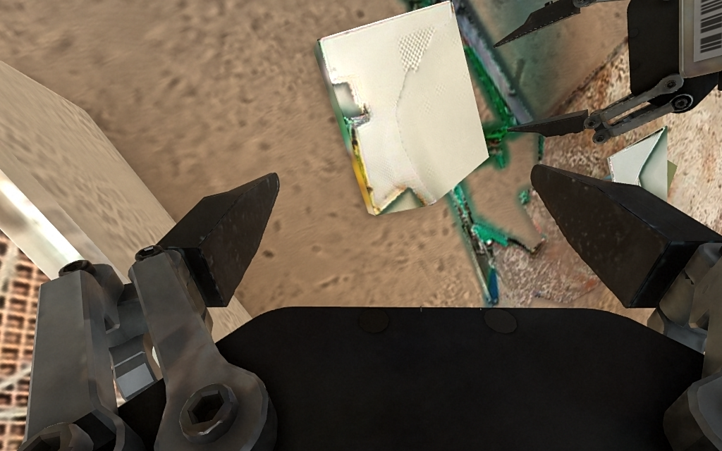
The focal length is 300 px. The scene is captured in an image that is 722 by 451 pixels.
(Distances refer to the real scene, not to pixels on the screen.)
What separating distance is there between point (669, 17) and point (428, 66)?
0.156 m

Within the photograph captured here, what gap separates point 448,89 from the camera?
0.928 feet

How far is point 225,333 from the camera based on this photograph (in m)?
0.198

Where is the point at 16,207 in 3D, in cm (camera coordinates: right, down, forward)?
(-10.4, -0.5, 9.1)

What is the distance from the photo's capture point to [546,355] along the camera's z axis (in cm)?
4.1

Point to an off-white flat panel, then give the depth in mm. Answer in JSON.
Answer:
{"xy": [386, 107], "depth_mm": 269}

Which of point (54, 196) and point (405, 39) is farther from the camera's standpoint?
point (405, 39)

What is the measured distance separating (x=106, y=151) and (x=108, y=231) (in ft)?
0.352

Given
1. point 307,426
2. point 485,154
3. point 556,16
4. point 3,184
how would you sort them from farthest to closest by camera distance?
1. point 485,154
2. point 556,16
3. point 3,184
4. point 307,426

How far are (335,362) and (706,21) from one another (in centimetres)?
21.1

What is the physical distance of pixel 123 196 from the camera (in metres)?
0.189

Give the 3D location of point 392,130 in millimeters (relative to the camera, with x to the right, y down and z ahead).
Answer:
(28, -87, 274)

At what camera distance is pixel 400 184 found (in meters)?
0.284

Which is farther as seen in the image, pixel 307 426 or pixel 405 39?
pixel 405 39

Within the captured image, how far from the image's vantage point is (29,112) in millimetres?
147

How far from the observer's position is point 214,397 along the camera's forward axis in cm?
3.1

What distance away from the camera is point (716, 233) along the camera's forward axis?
64mm

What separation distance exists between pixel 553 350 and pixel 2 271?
346 mm
